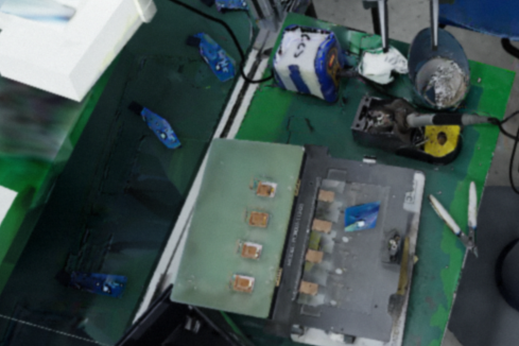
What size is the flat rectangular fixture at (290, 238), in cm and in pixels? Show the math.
Physical span ≈ 35.0 cm
Endpoints: (191, 217), (412, 266)
Apparent span = √((412 − 191)² + (266 − 217)²) = 226 px
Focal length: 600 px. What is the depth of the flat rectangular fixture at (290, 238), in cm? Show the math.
Depth = focal length × physical span ÷ apparent span = 600 × 35.0 ÷ 226 = 92.9 cm
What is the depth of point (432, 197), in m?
0.984
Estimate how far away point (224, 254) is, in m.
0.860
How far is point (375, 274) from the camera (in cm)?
84.9
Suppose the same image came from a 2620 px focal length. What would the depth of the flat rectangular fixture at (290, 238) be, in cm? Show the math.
Depth = focal length × physical span ÷ apparent span = 2620 × 35.0 ÷ 226 = 405.8 cm
